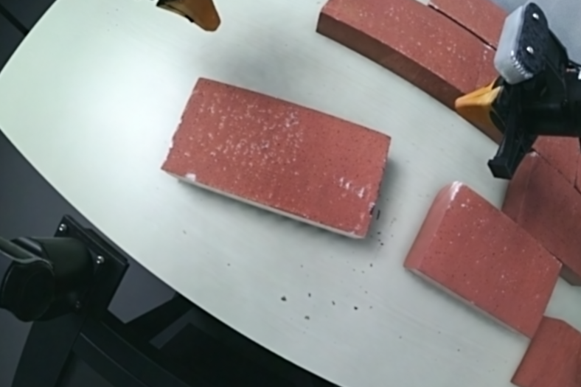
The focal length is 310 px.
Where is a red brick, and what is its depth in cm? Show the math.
Pixel: (273, 166)
Edge pixels: (179, 122), (378, 188)
Size in pixels = sqrt((378 - 179)**2 + (188 - 122)**2) = 210 px
Physical size ~ 23.5 cm
Distance = focal length * physical size / size in pixels = 310 * 23.5 / 210 = 34.7 cm
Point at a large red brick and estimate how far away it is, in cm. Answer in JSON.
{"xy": [458, 233], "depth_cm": 30.8}
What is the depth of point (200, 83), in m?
0.345
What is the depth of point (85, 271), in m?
0.303
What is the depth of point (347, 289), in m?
0.347
